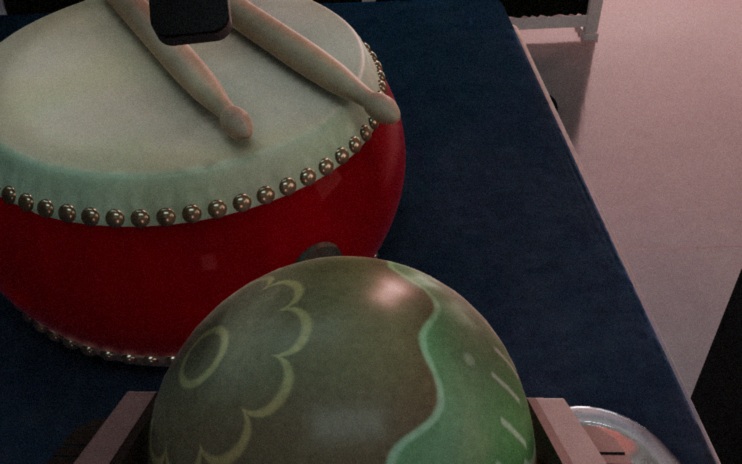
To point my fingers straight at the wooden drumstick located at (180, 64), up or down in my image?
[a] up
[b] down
a

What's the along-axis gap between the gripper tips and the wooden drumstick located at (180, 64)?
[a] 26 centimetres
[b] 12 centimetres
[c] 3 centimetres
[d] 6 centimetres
a

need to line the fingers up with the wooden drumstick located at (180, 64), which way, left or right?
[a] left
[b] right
a

